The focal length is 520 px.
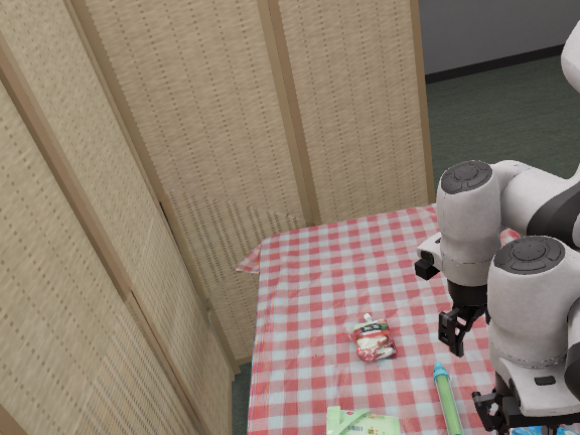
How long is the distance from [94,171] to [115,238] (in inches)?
6.60

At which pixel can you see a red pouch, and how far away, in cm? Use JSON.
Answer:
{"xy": [377, 345], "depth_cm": 115.7}

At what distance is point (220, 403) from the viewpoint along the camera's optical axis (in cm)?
185.9

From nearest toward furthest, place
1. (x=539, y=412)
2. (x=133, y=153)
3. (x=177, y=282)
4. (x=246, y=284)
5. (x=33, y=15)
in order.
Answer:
1. (x=539, y=412)
2. (x=33, y=15)
3. (x=133, y=153)
4. (x=177, y=282)
5. (x=246, y=284)

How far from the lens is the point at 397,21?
5.566 ft

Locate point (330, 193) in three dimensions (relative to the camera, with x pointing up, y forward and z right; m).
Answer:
(0.086, 1.881, 0.145)

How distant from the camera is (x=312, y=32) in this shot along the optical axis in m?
1.60

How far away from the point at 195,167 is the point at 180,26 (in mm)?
436

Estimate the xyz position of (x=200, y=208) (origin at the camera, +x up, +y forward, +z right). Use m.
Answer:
(0.029, 1.744, -0.303)

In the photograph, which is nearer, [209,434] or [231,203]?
[209,434]

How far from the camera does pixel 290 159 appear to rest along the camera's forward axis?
1.76 meters

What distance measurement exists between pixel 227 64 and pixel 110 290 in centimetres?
76.0

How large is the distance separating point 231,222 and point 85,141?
0.69 m

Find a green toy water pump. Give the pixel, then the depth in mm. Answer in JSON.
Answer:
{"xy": [441, 387], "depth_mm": 1042}

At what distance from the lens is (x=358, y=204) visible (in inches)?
76.92

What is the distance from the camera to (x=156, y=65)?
1.47m

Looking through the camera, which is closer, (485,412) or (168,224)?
(485,412)

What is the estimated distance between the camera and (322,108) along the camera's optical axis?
1721 mm

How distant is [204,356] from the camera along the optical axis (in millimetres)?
1808
